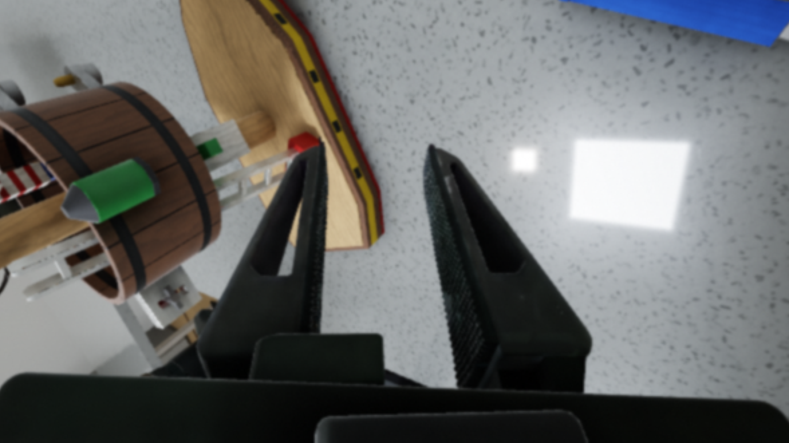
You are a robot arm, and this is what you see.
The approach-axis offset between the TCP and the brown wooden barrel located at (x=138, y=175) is 1 inch.
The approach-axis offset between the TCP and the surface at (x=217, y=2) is 7 inches.
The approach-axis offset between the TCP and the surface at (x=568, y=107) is 3 inches.
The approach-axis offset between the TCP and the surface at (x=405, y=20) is 5 inches.
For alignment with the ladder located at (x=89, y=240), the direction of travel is left.
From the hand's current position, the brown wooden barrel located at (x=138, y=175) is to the left.
